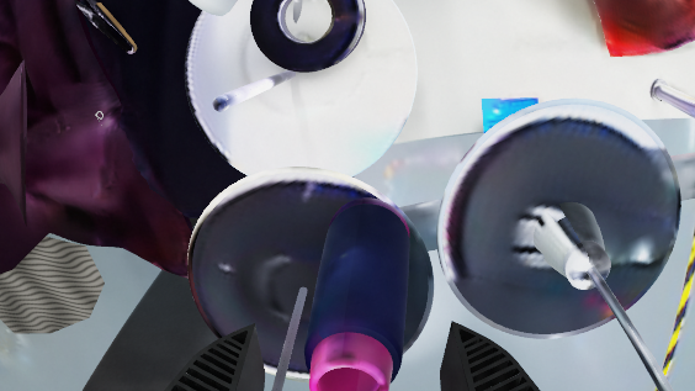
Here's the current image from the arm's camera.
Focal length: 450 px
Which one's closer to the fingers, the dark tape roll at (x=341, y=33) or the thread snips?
the dark tape roll
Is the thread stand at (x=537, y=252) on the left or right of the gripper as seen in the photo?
right
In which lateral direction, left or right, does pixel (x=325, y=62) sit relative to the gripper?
left
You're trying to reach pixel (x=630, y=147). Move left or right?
right
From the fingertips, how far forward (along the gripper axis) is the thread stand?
75 millimetres
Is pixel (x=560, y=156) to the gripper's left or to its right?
right
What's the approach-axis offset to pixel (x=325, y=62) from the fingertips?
238 millimetres
